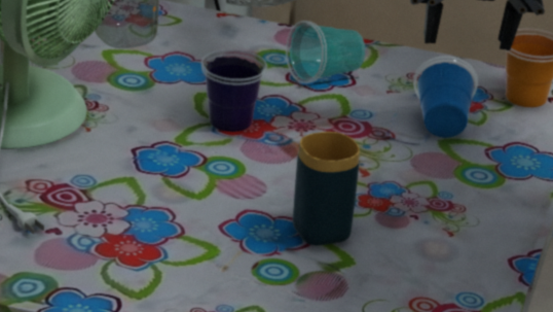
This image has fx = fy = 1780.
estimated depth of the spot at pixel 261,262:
1.9 meters
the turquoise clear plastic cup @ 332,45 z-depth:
2.2 meters
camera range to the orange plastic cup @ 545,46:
2.2 meters
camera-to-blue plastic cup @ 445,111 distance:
2.1 meters
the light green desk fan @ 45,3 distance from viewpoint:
1.9 meters
